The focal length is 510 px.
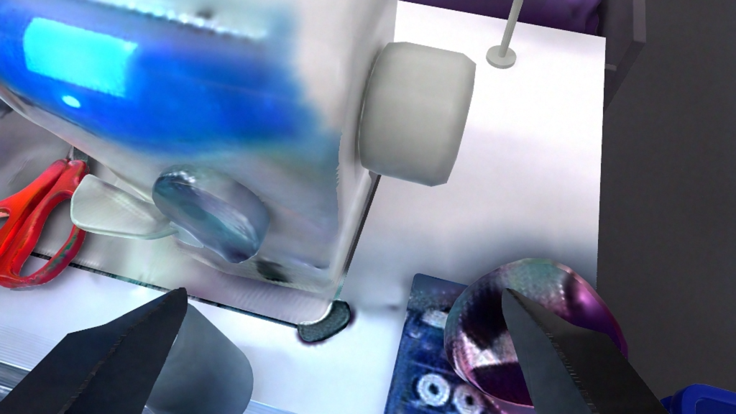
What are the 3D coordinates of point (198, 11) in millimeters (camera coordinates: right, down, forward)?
(-75, -86, 227)

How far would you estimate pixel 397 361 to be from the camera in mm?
354

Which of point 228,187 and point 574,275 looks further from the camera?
point 574,275

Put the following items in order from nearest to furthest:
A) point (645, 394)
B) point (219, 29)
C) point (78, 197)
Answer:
point (645, 394) → point (219, 29) → point (78, 197)

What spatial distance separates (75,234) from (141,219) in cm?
12.5

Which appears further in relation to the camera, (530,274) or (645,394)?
(530,274)

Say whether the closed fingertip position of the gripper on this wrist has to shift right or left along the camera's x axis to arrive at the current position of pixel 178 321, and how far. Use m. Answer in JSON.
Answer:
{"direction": "left", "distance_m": 0.044}

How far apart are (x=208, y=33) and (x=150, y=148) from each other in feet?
0.226

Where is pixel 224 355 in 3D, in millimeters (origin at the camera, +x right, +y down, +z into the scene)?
(-81, 83, 289)

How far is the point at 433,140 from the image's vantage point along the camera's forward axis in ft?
0.807

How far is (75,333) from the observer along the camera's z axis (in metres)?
0.108

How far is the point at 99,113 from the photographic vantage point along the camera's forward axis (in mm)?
248

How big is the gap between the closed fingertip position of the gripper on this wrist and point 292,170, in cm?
10.5

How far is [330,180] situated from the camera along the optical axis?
0.807 feet

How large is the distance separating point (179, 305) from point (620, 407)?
106mm

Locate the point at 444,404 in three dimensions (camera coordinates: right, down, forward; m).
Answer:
(0.051, 0.130, 0.340)

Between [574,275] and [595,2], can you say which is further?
[595,2]

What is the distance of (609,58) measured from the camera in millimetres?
628

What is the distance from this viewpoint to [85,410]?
9.2cm

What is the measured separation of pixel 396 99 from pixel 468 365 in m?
0.188

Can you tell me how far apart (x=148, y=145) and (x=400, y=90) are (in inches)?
5.04

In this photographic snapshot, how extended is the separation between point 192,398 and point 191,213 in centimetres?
9.8

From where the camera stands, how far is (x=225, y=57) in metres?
0.224

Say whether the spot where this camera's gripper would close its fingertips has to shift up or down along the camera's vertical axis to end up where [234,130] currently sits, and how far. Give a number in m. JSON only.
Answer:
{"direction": "up", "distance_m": 0.058}

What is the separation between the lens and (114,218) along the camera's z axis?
0.304 meters

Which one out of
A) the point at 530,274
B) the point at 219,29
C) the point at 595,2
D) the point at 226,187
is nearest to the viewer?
the point at 219,29

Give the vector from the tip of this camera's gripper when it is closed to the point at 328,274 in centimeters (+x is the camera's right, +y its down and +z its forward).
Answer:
(-2.2, 2.5, 21.5)
